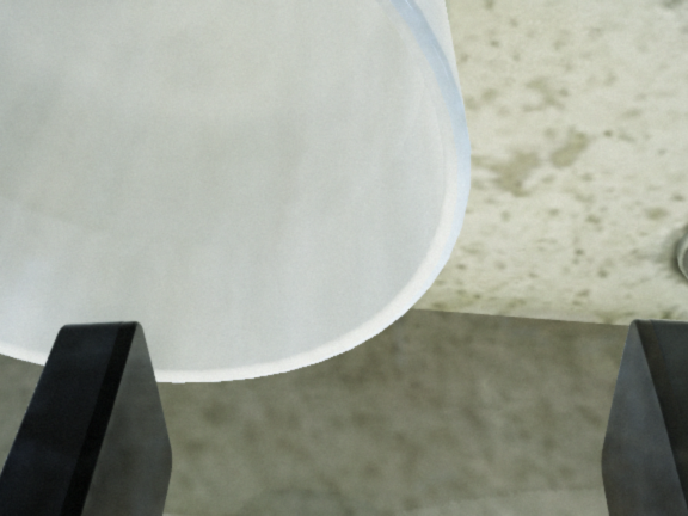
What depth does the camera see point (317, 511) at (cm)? 27.0 cm
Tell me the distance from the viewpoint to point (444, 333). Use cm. 30.5 cm
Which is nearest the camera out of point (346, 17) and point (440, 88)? Point (440, 88)
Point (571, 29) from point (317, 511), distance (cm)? 14.4 cm
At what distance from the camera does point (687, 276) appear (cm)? 27.4 cm
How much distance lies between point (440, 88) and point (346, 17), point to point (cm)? 8.3 cm
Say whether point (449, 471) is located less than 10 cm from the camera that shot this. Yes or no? No
